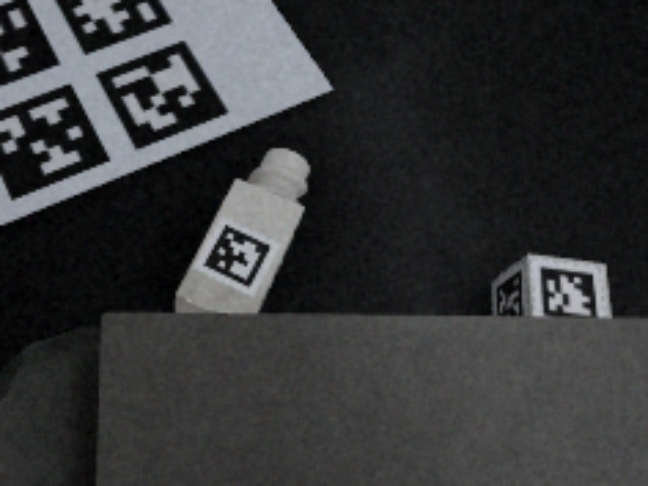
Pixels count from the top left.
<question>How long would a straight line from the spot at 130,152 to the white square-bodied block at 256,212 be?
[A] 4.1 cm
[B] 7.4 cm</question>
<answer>[B] 7.4 cm</answer>
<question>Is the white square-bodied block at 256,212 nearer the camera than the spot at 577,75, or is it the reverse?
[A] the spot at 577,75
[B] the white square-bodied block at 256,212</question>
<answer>[B] the white square-bodied block at 256,212</answer>
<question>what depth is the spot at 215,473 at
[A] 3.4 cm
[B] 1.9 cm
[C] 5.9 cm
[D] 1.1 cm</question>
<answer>[C] 5.9 cm</answer>
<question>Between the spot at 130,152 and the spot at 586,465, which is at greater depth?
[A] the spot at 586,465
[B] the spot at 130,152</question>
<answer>[B] the spot at 130,152</answer>
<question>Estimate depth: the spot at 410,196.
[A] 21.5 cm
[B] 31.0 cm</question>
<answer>[B] 31.0 cm</answer>
